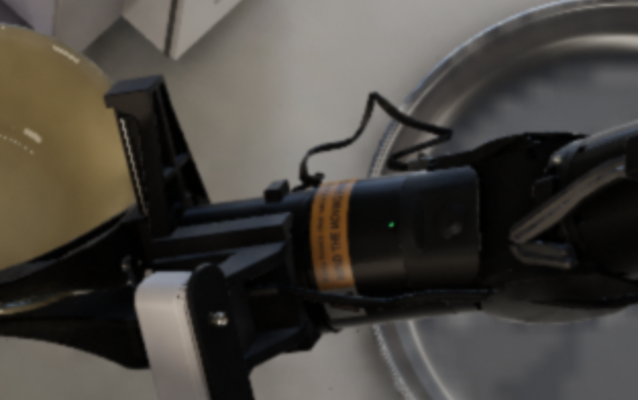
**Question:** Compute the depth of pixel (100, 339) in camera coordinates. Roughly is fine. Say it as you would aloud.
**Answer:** One hundred seventy-five centimetres

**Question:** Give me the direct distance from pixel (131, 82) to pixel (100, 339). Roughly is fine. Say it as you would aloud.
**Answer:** Ten centimetres

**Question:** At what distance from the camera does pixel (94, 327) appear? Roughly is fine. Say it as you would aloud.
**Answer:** One hundred seventy-five centimetres

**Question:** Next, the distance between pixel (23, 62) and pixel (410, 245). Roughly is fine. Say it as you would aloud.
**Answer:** Twenty-two centimetres

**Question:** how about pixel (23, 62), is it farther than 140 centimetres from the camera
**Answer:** Yes

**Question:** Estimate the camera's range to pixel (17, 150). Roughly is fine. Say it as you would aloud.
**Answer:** One hundred eighty-five centimetres

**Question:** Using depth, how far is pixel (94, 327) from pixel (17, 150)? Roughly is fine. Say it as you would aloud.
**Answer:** Thirteen centimetres

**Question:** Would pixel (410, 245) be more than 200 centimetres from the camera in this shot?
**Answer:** No

